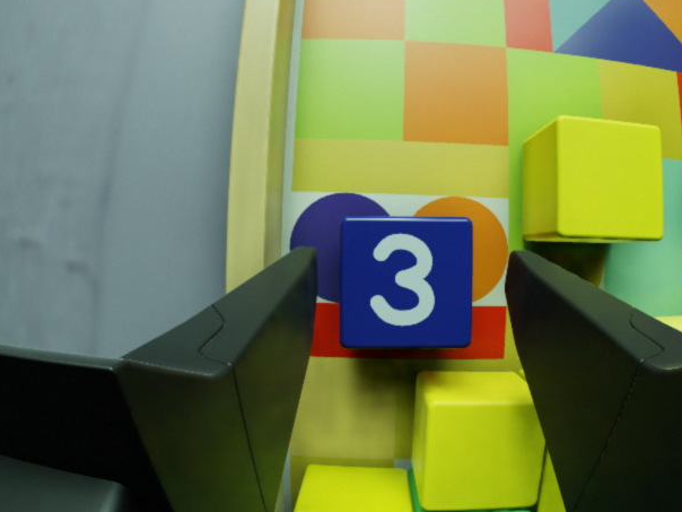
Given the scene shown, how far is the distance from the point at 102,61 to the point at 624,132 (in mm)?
160

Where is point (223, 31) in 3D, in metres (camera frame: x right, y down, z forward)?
(-0.038, -0.071, 0.145)

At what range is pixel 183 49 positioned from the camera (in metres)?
0.15

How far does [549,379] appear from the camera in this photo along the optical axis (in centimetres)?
8.2

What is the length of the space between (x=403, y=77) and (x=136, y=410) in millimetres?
122

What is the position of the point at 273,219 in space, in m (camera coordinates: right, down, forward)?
(-0.017, -0.009, 0.127)

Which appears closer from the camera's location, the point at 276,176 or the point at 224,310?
the point at 224,310

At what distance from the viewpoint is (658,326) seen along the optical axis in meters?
0.06

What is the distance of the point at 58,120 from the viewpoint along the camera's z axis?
5.88 inches

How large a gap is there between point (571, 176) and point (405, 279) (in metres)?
0.04

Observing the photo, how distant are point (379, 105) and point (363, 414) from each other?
3.43 inches

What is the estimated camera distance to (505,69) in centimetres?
13.4

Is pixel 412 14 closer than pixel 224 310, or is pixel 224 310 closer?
pixel 224 310

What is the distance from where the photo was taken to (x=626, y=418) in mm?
58

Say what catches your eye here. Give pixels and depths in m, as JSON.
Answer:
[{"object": "blue block", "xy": [402, 293], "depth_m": 0.107}, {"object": "yellow cube", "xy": [566, 182], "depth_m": 0.104}]

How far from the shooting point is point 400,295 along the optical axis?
0.11 m

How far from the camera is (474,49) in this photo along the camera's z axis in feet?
0.44

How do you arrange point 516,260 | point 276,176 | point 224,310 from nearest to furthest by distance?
point 224,310, point 516,260, point 276,176
